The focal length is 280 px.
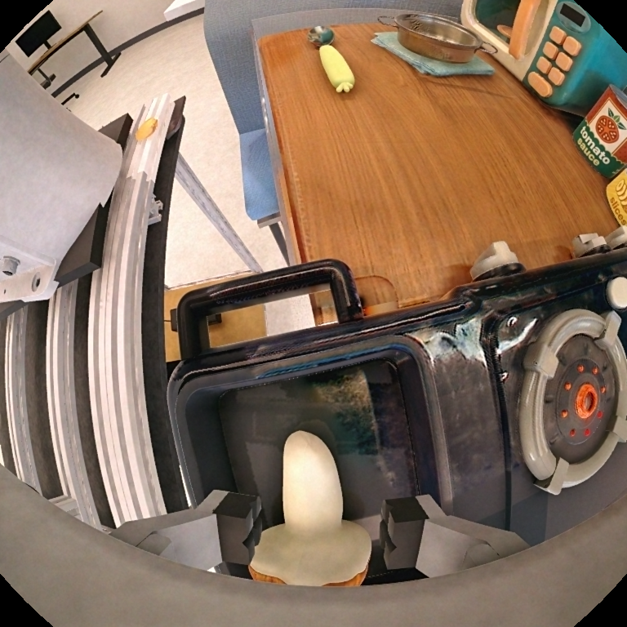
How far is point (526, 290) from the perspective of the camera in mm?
97

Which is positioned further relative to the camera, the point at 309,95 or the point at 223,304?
the point at 309,95

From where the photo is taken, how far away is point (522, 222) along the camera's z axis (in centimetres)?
15.0

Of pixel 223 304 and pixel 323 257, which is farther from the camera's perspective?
pixel 323 257

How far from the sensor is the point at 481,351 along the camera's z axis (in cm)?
9.4

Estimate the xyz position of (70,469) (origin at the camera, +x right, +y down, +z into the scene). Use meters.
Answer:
(-0.193, 0.124, 0.138)

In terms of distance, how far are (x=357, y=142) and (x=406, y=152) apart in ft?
0.12

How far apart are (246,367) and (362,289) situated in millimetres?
78

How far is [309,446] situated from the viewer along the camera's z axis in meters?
0.10

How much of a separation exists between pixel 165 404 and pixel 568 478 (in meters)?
0.25

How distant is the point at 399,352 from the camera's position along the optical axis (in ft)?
0.33

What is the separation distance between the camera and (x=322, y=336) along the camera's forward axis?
103 mm

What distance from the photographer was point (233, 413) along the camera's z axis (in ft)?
0.41

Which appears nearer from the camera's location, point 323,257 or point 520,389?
point 520,389

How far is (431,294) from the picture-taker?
0.478 ft

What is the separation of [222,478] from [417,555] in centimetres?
9.1

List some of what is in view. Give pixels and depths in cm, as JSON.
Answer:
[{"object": "round metal container", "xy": [452, 44], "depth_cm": 15.6}, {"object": "light blue folded cloth", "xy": [430, 67], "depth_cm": 18.4}]

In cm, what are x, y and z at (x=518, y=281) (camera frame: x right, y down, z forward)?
(9.0, -1.4, 10.0)
